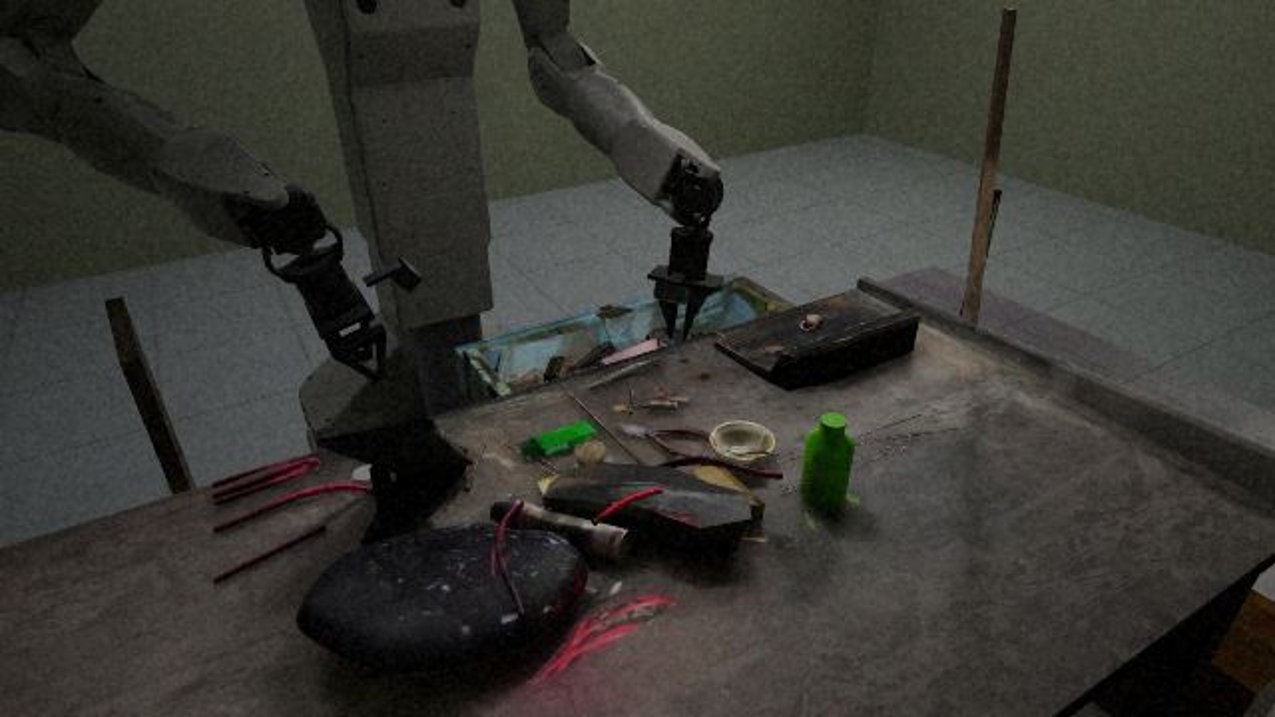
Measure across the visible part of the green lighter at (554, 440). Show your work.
Physical size: about 8.4 cm
Edges: (522, 452), (593, 428)
Size in pixels = sqrt((593 - 522)^2 + (452 - 428)^2) = 75 px
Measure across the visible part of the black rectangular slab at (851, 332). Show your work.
Physical size: about 23.5 cm
Edges: (745, 367), (915, 312)
Size in pixels = sqrt((915 - 745)^2 + (367 - 312)^2) = 179 px
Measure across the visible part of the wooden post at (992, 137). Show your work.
Physical size: about 38.4 cm
Edges: (969, 320), (1009, 8)
Size in pixels = sqrt((1009 - 969)^2 + (320 - 8)^2) = 315 px
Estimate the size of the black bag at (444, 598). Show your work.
Physical size: about 22.7 cm
Edges: (299, 628), (587, 570)
Size in pixels = sqrt((587 - 299)^2 + (628 - 570)^2) = 294 px
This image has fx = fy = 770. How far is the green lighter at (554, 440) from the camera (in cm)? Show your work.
Distance from the camera = focal length * physical size / size in pixels = 770 * 8.4 / 75 = 86.2 cm
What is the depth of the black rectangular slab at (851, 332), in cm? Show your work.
Distance from the camera = focal length * physical size / size in pixels = 770 * 23.5 / 179 = 101.1 cm
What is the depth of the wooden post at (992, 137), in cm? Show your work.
Distance from the camera = focal length * physical size / size in pixels = 770 * 38.4 / 315 = 93.9 cm
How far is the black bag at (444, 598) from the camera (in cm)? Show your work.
Distance from the camera = focal length * physical size / size in pixels = 770 * 22.7 / 294 = 59.5 cm
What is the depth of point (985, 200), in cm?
96.2
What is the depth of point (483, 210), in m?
1.242
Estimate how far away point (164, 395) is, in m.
2.219
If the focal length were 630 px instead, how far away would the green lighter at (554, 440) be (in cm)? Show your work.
Distance from the camera = focal length * physical size / size in pixels = 630 * 8.4 / 75 = 70.6 cm
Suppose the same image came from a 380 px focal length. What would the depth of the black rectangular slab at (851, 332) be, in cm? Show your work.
Distance from the camera = focal length * physical size / size in pixels = 380 * 23.5 / 179 = 49.9 cm
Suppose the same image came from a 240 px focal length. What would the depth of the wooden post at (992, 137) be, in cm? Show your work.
Distance from the camera = focal length * physical size / size in pixels = 240 * 38.4 / 315 = 29.3 cm
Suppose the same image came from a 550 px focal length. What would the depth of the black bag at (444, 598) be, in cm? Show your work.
Distance from the camera = focal length * physical size / size in pixels = 550 * 22.7 / 294 = 42.5 cm
